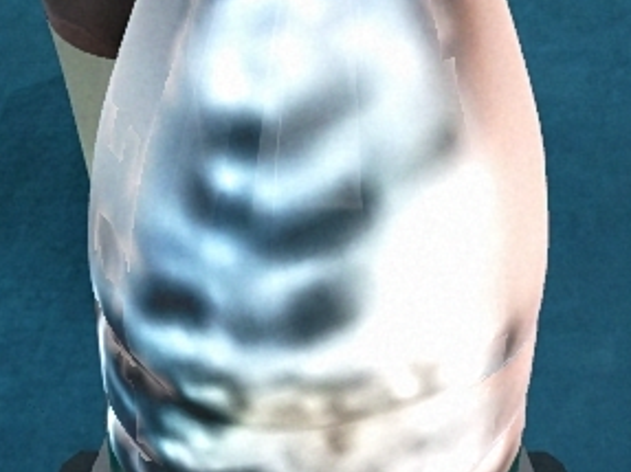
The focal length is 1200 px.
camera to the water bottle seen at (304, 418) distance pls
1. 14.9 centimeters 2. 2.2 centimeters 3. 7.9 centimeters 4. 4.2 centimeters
1. 14.9 centimeters
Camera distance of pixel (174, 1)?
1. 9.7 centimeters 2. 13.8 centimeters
2. 13.8 centimeters
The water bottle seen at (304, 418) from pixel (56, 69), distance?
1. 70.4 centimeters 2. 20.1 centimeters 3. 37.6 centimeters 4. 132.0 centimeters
3. 37.6 centimeters
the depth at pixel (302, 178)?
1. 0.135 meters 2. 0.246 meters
1. 0.135 meters
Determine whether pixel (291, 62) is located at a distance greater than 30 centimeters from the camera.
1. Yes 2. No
2. No
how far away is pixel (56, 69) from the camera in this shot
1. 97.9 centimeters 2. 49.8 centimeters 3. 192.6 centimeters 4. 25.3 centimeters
2. 49.8 centimeters
